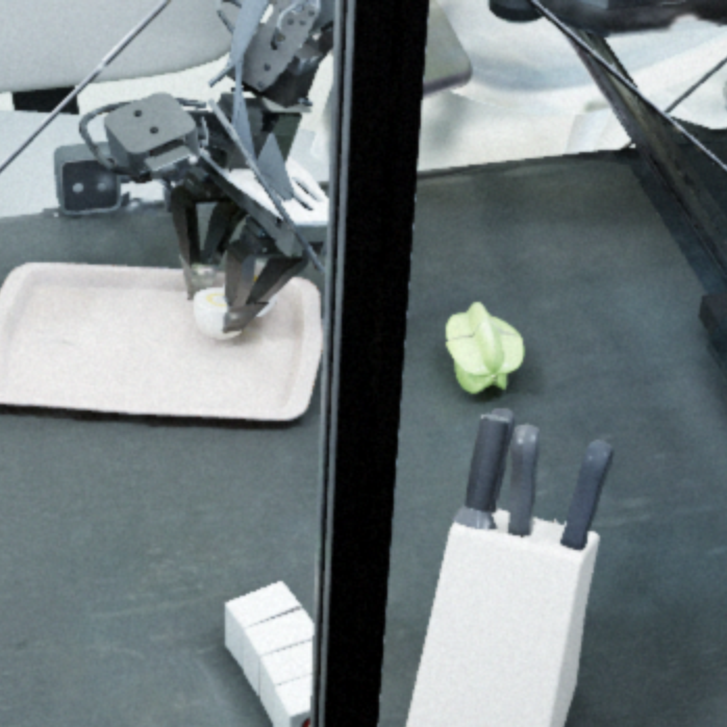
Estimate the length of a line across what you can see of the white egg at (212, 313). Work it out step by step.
Physical size ≈ 3.7 cm
Endpoints: (205, 289), (221, 339)
Size in the image = sqrt((221 - 205)^2 + (339 - 289)^2) = 52 px
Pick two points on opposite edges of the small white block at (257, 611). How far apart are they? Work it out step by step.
Physical size ≈ 4.8 cm
Endpoints: (225, 645), (283, 585)
Size in the image = sqrt((283 - 225)^2 + (645 - 585)^2) = 83 px
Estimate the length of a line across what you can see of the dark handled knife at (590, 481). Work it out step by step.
Physical size ≈ 5.7 cm
Endpoints: (570, 549), (602, 441)
Size in the image = sqrt((602 - 570)^2 + (549 - 441)^2) = 113 px
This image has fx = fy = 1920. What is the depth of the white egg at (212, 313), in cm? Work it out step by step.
Distance from the camera = focal length * physical size / size in the image = 1920 * 3.7 / 52 = 136.6 cm
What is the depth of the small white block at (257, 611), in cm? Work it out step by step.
Distance from the camera = focal length * physical size / size in the image = 1920 * 4.8 / 83 = 111.0 cm
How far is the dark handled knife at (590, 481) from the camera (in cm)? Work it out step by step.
Distance from the camera = focal length * physical size / size in the image = 1920 * 5.7 / 113 = 96.8 cm
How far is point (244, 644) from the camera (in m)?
1.06
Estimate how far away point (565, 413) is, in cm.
124.9
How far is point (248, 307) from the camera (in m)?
1.26
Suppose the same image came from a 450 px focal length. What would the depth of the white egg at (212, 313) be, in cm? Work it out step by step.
Distance from the camera = focal length * physical size / size in the image = 450 * 3.7 / 52 = 32.0 cm
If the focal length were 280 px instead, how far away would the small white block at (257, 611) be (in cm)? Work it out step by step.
Distance from the camera = focal length * physical size / size in the image = 280 * 4.8 / 83 = 16.2 cm
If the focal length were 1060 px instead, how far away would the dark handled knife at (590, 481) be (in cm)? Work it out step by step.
Distance from the camera = focal length * physical size / size in the image = 1060 * 5.7 / 113 = 53.5 cm
